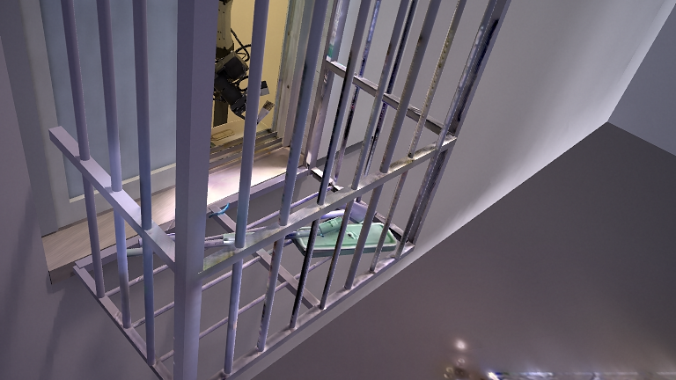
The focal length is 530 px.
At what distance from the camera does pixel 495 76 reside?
8.735 feet

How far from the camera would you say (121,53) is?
4.055ft

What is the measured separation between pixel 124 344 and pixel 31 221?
64.1cm

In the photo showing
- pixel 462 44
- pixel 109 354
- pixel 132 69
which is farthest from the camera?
pixel 462 44

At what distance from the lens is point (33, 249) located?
1.20 meters

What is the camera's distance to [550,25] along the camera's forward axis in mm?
2839

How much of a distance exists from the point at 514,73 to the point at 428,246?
3.999 feet

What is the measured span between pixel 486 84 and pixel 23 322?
7.211 ft

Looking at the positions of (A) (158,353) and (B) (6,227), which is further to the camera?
(A) (158,353)

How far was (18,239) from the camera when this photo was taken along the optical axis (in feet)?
3.81

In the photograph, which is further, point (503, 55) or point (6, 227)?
point (503, 55)

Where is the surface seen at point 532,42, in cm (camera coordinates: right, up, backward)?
(103.5, 78.2, -279.2)

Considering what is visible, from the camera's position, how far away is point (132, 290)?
153.5 centimetres

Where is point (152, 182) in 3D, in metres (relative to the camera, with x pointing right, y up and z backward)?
(-0.533, 0.022, -1.514)

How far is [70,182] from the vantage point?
1.33m

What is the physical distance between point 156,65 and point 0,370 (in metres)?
0.87

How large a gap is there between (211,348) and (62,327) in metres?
0.75

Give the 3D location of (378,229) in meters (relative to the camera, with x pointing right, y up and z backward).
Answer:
(0.121, -0.119, -1.593)

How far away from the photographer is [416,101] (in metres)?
2.19

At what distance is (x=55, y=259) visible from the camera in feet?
4.26

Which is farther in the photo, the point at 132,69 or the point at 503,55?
the point at 503,55

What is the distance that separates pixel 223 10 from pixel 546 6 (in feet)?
5.46

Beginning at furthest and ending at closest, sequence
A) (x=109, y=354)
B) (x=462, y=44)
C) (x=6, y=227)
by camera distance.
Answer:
(x=462, y=44), (x=109, y=354), (x=6, y=227)
